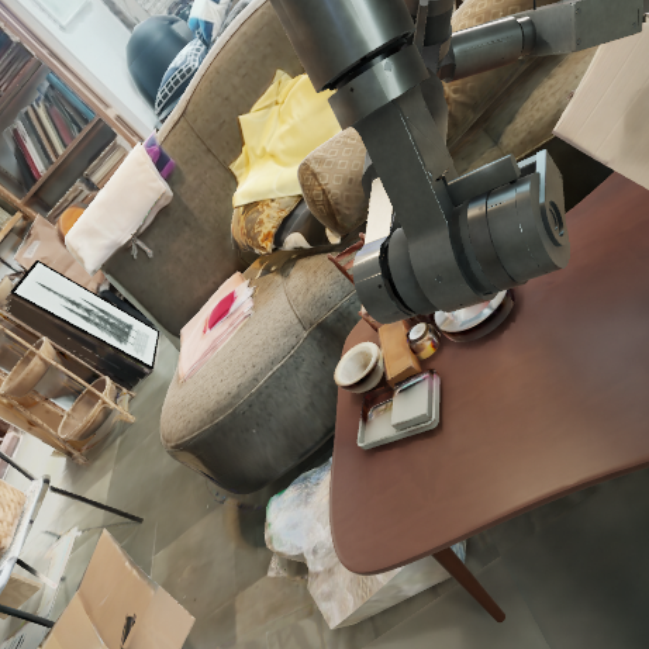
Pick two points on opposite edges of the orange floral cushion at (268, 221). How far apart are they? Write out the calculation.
Real size ≈ 16.0 cm
Opposite edges: (265, 199), (273, 253)
Size in pixels = √((273 - 265)² + (253 - 199)²) = 55 px
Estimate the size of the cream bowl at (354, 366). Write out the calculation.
Real size ≈ 11.0 cm
Opposite edges: (341, 388), (379, 350)
Size in pixels = √((379 - 341)² + (388 - 350)²) = 54 px
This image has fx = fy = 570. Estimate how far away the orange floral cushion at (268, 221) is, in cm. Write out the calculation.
Depth = focal length × real size / size in pixels = 570 × 16.0 / 55 = 165.8 cm
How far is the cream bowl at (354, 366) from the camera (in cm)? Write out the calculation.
Depth = focal length × real size / size in pixels = 570 × 11.0 / 54 = 116.1 cm
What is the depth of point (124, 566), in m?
1.479
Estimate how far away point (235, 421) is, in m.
1.586
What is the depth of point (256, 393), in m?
1.554
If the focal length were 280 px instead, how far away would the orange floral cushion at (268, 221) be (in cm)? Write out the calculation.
Depth = focal length × real size / size in pixels = 280 × 16.0 / 55 = 81.5 cm
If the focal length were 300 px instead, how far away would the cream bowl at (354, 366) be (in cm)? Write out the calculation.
Depth = focal length × real size / size in pixels = 300 × 11.0 / 54 = 61.1 cm
